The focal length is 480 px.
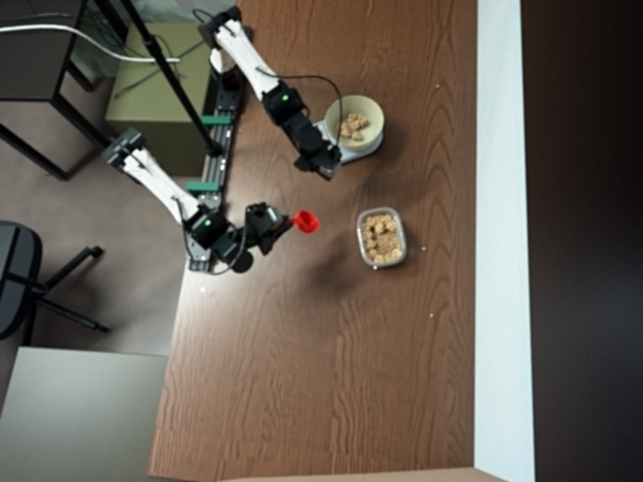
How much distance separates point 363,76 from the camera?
1.549 meters

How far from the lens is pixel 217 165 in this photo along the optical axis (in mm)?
1476

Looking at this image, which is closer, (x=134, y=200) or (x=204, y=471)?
(x=204, y=471)

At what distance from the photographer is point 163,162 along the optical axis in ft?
7.282

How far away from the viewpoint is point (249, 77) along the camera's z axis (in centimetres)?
113.6

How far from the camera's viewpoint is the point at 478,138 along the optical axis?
1.415 m

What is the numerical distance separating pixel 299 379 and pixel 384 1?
4.155ft

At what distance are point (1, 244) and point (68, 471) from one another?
2.464 feet

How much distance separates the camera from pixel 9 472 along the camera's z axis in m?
1.279

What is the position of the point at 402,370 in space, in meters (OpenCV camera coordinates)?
(0.209, 0.335, 1.244)

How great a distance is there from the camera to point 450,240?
134.2 centimetres

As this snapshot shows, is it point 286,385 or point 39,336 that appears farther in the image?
point 39,336

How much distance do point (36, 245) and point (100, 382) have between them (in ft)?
2.453

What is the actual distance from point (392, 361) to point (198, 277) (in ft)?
1.943

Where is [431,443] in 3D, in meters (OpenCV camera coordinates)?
(0.270, 0.496, 1.181)

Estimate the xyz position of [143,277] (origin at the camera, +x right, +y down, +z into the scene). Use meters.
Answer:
(-0.813, 0.169, 2.207)

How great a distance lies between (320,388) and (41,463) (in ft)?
2.522

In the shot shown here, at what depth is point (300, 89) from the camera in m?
1.560

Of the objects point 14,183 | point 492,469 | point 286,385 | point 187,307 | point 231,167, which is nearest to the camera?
point 492,469

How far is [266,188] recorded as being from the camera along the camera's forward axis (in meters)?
1.457

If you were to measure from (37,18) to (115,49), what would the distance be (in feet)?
1.998

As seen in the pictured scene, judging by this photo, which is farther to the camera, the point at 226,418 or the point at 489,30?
the point at 489,30

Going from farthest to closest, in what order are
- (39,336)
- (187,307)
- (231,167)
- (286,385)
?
(39,336) → (231,167) → (187,307) → (286,385)
